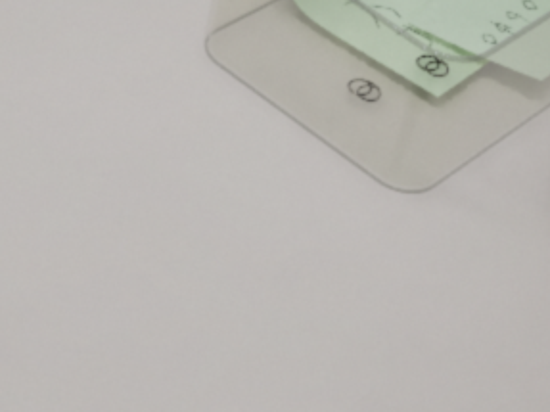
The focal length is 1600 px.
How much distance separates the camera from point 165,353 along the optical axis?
0.433 m

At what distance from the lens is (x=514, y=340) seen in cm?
46.5

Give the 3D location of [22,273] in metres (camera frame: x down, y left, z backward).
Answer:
(0.019, 0.070, -0.444)

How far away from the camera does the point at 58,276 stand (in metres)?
0.445

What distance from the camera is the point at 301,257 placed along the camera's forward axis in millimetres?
471

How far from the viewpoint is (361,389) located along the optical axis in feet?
1.438

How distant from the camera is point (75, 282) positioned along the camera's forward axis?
0.445 m

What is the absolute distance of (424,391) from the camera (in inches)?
17.43

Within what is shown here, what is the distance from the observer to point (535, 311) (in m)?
0.475

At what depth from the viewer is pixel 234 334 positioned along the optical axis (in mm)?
444

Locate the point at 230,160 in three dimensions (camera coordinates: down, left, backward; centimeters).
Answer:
(-1.4, 1.4, -49.6)
